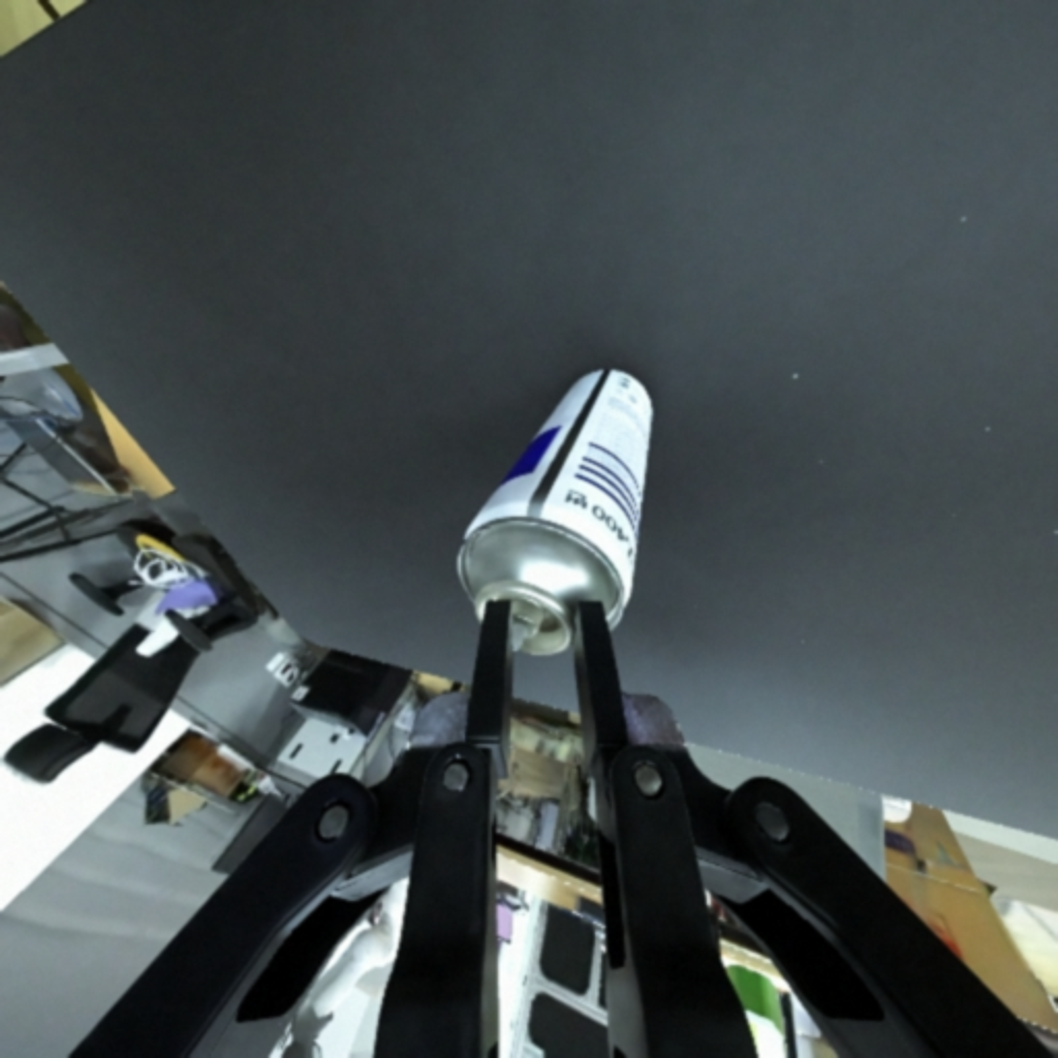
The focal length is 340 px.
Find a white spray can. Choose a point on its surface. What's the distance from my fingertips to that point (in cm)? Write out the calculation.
Where the fingertips would meet: pixel (542, 622), depth ~ 10.3 cm
White spray can: pixel (581, 519), depth ~ 10.0 cm
Forward = object depth - fingertip depth = 10.0 - 10.3 = -0.3 cm
Right of the fingertips ~ 1.1 cm
Down from the fingertips ~ -3.0 cm
Total distance = sqrt(forward**2 + right**2 + down**2) = sqrt((-0.3)**2 + 1.1**2 + (-3.0)**2) = 3.2 cm
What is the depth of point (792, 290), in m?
0.174
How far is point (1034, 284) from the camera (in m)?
0.150
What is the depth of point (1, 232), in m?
0.303
